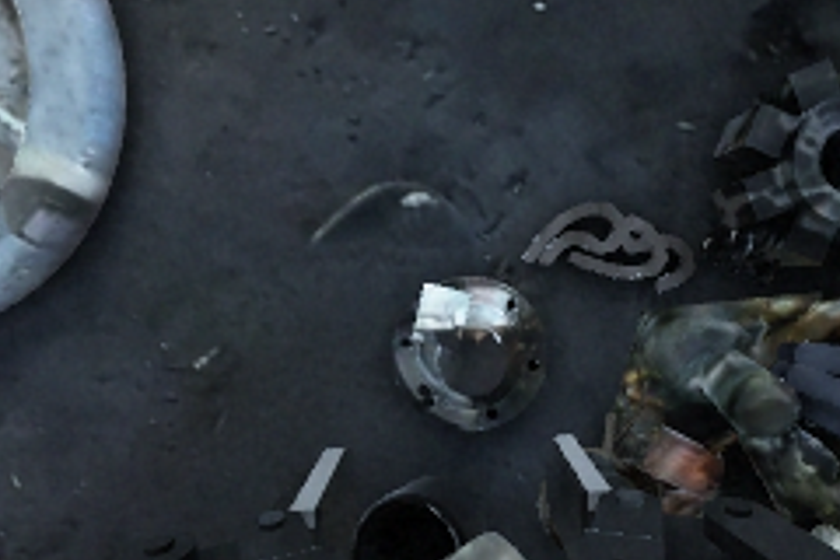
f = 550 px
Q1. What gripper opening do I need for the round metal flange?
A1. 6.9 centimetres

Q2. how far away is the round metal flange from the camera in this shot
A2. 20.8 centimetres

